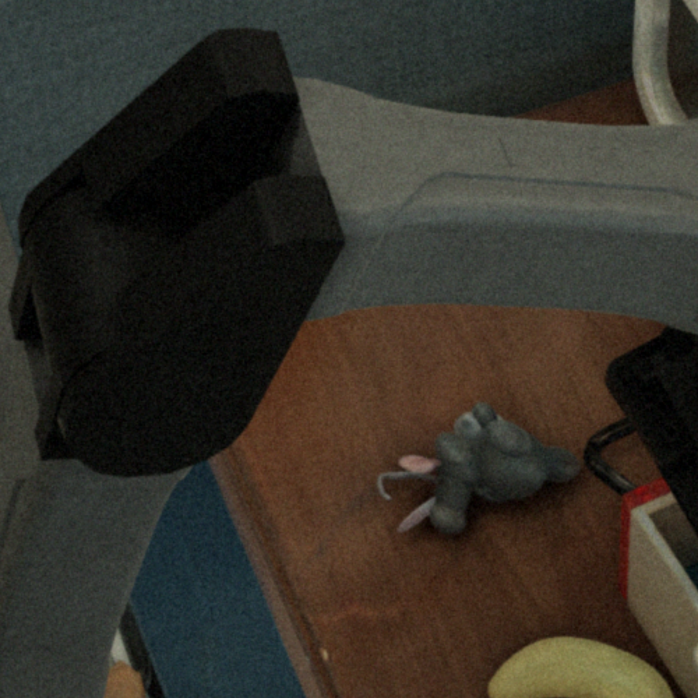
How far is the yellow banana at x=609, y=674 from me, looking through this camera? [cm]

110.1 cm

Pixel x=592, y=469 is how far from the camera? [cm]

114.7 cm

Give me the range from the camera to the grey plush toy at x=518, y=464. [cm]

116.5 cm

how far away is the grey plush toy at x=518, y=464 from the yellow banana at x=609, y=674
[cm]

11.9 cm

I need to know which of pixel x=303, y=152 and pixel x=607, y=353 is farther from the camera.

Pixel x=607, y=353

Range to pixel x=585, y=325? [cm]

124.8 cm

